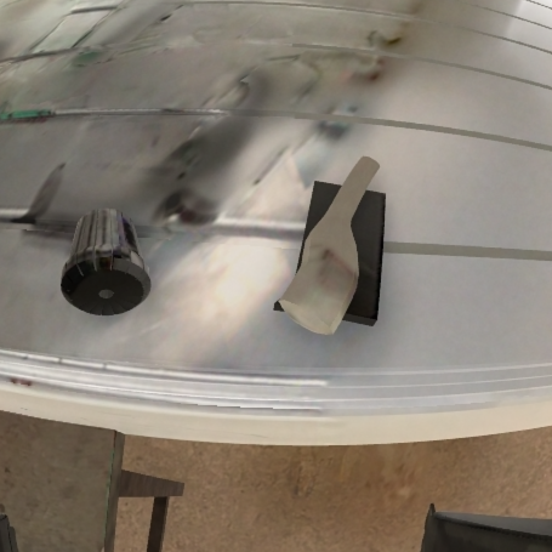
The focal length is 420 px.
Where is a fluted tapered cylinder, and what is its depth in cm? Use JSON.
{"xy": [94, 268], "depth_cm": 20.7}
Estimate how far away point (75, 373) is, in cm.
24.5
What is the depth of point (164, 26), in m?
0.433
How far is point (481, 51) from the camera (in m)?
0.424
